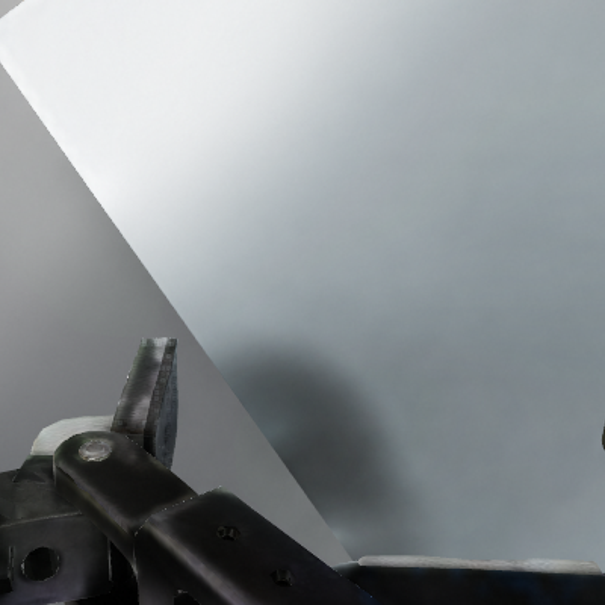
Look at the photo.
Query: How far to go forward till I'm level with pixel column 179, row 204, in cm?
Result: 15.9 cm
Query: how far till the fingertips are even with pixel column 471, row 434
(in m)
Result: 0.145 m
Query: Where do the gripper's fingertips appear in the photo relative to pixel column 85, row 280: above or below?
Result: below
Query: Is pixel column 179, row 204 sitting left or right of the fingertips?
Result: left
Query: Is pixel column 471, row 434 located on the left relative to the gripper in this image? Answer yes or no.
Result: no
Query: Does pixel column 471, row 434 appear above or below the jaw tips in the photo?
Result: below
